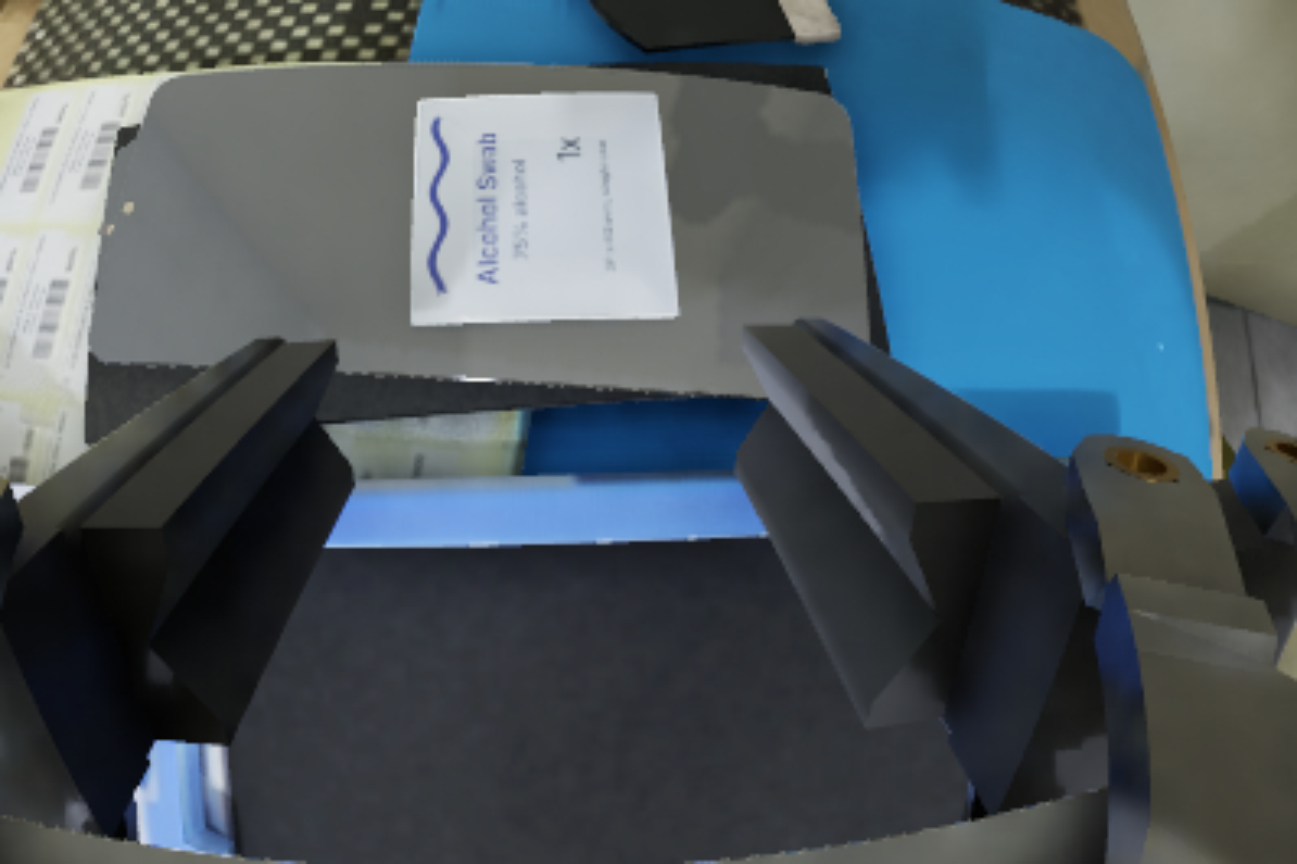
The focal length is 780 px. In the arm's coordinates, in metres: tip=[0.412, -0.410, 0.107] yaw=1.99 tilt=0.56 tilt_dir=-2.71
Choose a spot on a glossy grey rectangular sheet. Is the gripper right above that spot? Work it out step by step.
Glossy grey rectangular sheet: pixel (223, 197)
Where the gripper would land: (546, 448)
Gap right in the image ≈ -0.068 m
Gap up in the image ≈ 0.056 m
Image right, in the arm's axes = (cos(yaw), sin(yaw)) = (cos(1.99), sin(1.99)) = (-0.407, 0.913)
Image up, in the arm's axes = (-sin(yaw), cos(yaw)) = (-0.913, -0.407)
Move = gap right * image right + gap up * image up = -0.068 * (-0.407, 0.913) + 0.056 * (-0.913, -0.407) = (-0.023, -0.085) m
Goal = tip + move = (0.412, -0.410) + (-0.023, -0.085) = (0.389, -0.495) m
Length of the move = sqrt((-0.023)^2 + (-0.085)^2) = 0.088 m
Lined up (within 0.02 m)? 0.088 >= 0.02, so no
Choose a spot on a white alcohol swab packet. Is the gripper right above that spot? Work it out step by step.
White alcohol swab packet: pixel (493, 190)
Where the gripper would land: (546, 448)
Gap right in the image ≈ -0.009 m
Gap up in the image ≈ 0.050 m
Image right, in the arm's axes = (cos(yaw), sin(yaw)) = (cos(1.99), sin(1.99)) = (-0.407, 0.913)
Image up, in the arm's axes = (-sin(yaw), cos(yaw)) = (-0.913, -0.407)
Move = gap right * image right + gap up * image up = -0.009 * (-0.407, 0.913) + 0.050 * (-0.913, -0.407) = (-0.042, -0.029) m
Goal = tip + move = (0.412, -0.410) + (-0.042, -0.029) = (0.370, -0.439) m
Length of the move = sqrt((-0.042)^2 + (-0.029)^2) = 0.051 m
Lined up (within 0.02 m)? 0.051 >= 0.02, so no
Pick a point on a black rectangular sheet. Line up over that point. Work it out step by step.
Black rectangular sheet: pixel (363, 402)
Where the gripper would land: (546, 448)
Gap right in the image ≈ -0.035 m
Gap up in the image ≈ 0.009 m
Image right, in the arm's axes = (cos(yaw), sin(yaw)) = (cos(1.99), sin(1.99)) = (-0.407, 0.913)
Image up, in the arm's axes = (-sin(yaw), cos(yaw)) = (-0.913, -0.407)
Move = gap right * image right + gap up * image up = -0.035 * (-0.407, 0.913) + 0.009 * (-0.913, -0.407) = (0.006, -0.036) m
Goal = tip + move = (0.412, -0.410) + (0.006, -0.036) = (0.418, -0.446) m
Length of the move = sqrt(0.006^2 + (-0.036)^2) = 0.036 m
Already lined up (within 0.02 m)? 0.036 >= 0.02, so no
